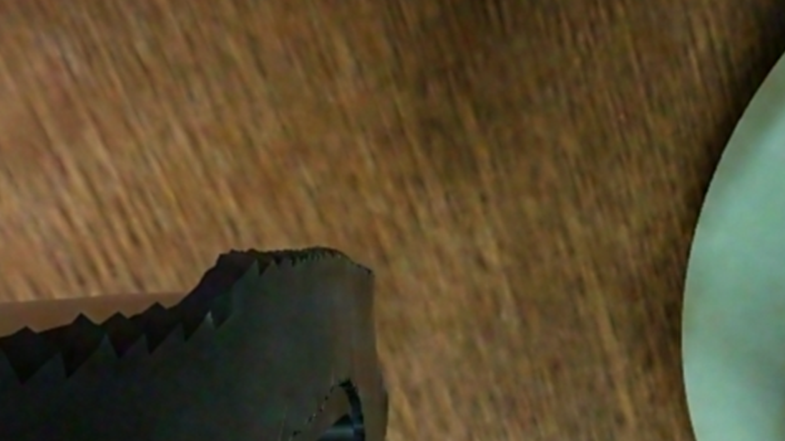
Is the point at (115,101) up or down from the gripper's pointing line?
up
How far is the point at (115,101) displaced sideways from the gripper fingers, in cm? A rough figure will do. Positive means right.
-5
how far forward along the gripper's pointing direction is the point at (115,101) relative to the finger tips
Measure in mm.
18
